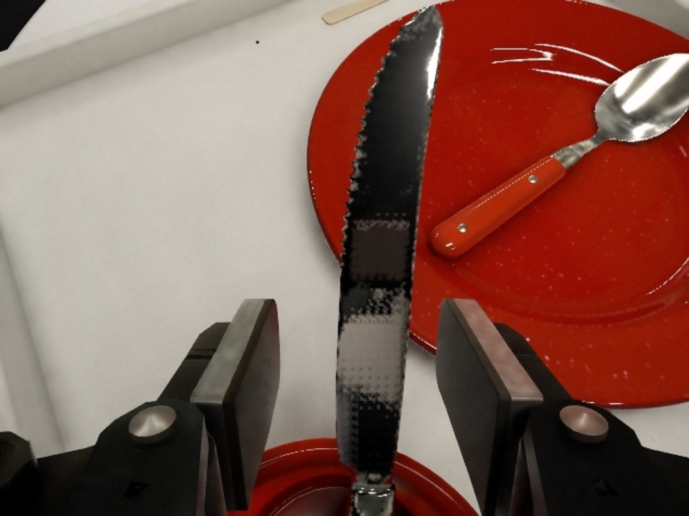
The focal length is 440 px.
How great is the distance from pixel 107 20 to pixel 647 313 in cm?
34.0

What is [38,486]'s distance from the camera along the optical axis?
0.051 metres

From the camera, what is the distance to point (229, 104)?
0.906 ft

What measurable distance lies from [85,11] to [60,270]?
8.56 inches

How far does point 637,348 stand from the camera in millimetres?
190

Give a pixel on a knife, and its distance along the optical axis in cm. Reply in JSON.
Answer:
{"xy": [382, 310], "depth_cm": 10.0}

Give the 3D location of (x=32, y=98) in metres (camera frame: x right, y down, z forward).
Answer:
(-0.194, -0.100, 0.277)

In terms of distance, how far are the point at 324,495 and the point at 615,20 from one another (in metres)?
0.318

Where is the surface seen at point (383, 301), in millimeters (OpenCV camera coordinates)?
(9, 10, 99)

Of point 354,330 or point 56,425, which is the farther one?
point 56,425

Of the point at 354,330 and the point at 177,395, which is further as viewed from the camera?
the point at 354,330

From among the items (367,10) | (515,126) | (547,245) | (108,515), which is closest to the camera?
(108,515)

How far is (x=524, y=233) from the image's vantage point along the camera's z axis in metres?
0.231

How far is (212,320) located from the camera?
0.213 meters

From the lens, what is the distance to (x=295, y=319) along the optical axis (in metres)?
0.213

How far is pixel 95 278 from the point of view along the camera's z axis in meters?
0.223

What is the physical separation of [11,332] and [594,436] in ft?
0.748

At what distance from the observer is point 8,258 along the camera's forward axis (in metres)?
0.225

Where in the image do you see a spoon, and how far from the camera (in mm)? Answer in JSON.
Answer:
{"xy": [648, 88], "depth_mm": 263}
